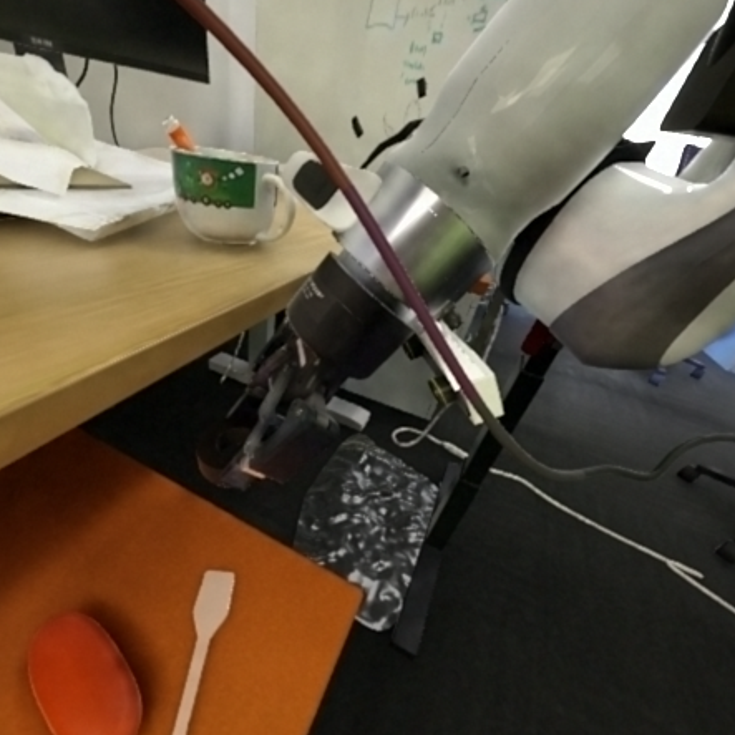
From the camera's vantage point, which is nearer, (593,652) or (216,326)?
(216,326)

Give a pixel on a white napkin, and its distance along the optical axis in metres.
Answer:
(30, 105), 0.369 metres

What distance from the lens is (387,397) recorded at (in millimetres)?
1379

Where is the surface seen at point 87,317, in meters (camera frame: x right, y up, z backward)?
(-0.194, 0.032, -0.219)

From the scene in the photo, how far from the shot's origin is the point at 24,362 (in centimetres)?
16.7

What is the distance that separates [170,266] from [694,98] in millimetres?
354

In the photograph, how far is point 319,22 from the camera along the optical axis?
107.8 centimetres

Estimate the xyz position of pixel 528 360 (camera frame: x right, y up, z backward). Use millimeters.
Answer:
(249, 0, -634)

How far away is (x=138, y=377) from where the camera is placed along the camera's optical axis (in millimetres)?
206

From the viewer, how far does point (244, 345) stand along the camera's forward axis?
63.76 inches

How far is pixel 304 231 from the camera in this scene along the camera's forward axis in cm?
56.2

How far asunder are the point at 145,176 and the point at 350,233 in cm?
46.2

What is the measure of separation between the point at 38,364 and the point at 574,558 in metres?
1.25

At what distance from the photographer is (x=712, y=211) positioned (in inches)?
7.79

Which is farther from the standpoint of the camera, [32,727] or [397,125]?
[397,125]

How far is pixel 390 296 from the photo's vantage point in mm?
210

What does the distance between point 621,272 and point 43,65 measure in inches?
23.15

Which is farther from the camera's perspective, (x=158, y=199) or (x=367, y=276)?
(x=158, y=199)
